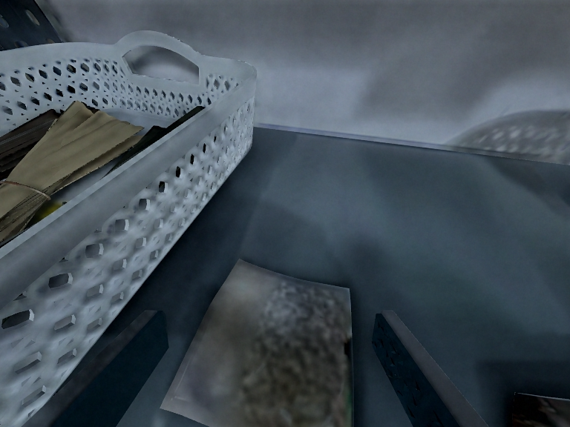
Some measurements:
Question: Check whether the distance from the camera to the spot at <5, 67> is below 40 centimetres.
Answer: Yep

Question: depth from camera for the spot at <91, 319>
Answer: Looking through the camera, the spot at <91, 319> is about 8.1 centimetres away.

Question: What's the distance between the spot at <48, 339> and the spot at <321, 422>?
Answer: The straight-line distance between the spot at <48, 339> and the spot at <321, 422> is 10.6 centimetres.

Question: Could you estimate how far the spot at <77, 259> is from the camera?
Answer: From the lens, the spot at <77, 259> is about 6.6 centimetres away.

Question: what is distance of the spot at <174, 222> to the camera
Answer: Relative to the camera, the spot at <174, 222> sits at a depth of 11.3 centimetres.

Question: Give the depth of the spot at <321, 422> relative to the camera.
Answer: The distance from the camera to the spot at <321, 422> is 7.0 centimetres.

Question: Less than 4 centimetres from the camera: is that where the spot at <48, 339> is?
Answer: Nope

